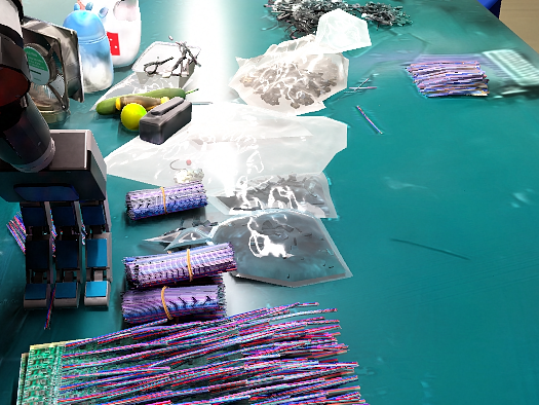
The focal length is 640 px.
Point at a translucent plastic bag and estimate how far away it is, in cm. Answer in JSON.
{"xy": [247, 144], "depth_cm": 95.2}
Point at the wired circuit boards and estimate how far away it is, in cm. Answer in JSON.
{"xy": [206, 348], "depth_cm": 56.9}
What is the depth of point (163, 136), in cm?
97.9
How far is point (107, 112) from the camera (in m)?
1.044
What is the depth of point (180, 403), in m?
0.524
